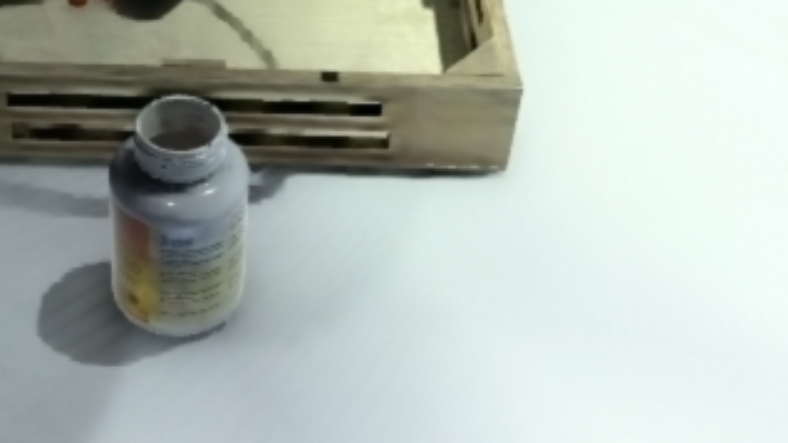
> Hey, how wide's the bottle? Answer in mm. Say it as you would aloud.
Fifty-four millimetres
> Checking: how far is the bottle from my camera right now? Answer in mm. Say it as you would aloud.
Five hundred forty-four millimetres
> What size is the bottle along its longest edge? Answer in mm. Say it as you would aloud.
One hundred one millimetres
